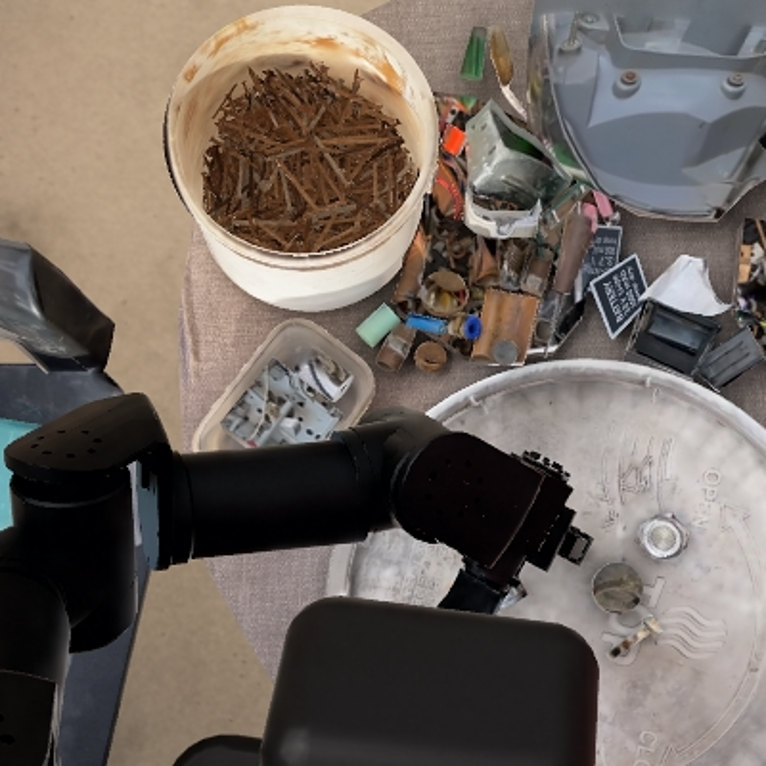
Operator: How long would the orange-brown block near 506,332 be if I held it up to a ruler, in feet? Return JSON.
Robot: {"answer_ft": 0.2}
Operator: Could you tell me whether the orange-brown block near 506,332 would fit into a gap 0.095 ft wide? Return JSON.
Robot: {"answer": false}
